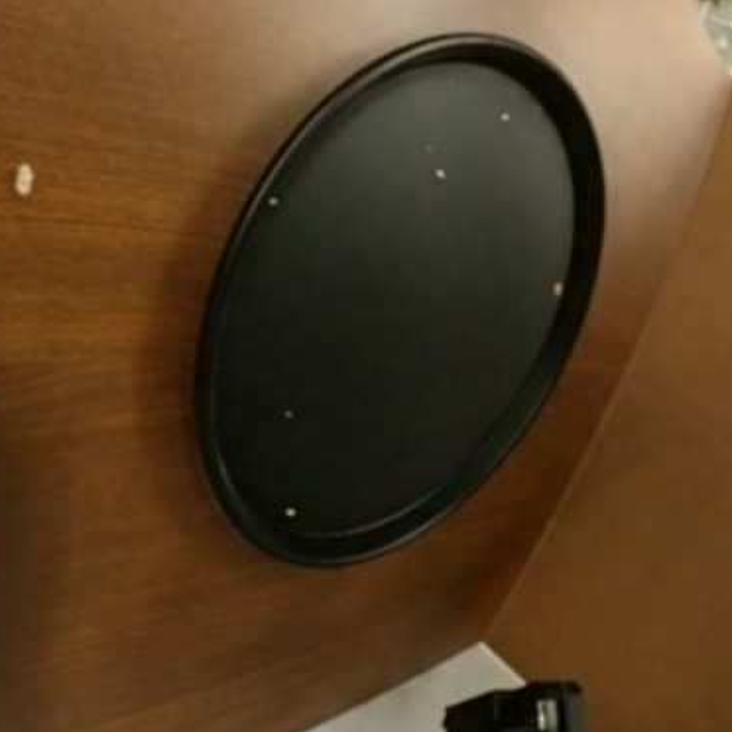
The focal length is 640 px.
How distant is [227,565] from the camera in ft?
1.265

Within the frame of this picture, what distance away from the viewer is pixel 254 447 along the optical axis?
0.351 m

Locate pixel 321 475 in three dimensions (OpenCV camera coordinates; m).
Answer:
(-0.028, 0.069, 0.404)

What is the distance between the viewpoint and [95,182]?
0.232 m

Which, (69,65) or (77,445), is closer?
(69,65)

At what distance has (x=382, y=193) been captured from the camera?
336 millimetres

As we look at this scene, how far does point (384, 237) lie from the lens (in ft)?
1.151

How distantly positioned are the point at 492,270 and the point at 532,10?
178 mm

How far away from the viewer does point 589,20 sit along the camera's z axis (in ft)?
1.311

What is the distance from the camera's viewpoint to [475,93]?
35.0 centimetres

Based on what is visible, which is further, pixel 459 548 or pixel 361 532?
pixel 459 548

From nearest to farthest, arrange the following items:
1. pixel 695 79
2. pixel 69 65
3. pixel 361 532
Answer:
pixel 69 65
pixel 361 532
pixel 695 79

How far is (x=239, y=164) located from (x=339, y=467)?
0.213 m

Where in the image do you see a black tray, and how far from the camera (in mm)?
(437,199), 367 mm

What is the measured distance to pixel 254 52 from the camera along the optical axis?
0.254 m

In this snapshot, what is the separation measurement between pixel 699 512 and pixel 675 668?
0.188 m

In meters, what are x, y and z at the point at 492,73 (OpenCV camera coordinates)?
(0.077, -0.174, 0.352)

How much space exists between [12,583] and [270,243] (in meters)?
0.211
